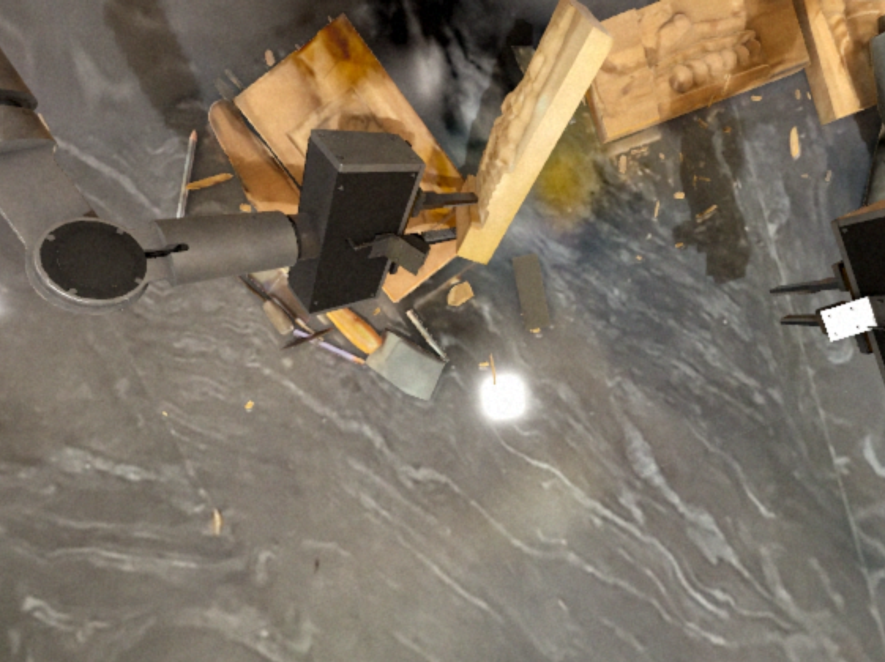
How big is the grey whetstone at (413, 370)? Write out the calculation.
Physical size: about 9.5 cm
Endpoints: (377, 349), (436, 383)
Size in the image = sqrt((436 - 377)^2 + (383 - 349)^2) = 68 px
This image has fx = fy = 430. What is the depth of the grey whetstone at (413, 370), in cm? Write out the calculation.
Distance = focal length * physical size / size in the image = 430 * 9.5 / 68 = 60.1 cm
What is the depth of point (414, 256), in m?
0.39
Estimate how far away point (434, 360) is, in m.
0.60
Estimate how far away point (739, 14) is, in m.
0.56
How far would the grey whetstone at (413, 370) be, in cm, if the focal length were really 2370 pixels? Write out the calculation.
Distance = focal length * physical size / size in the image = 2370 * 9.5 / 68 = 331.1 cm
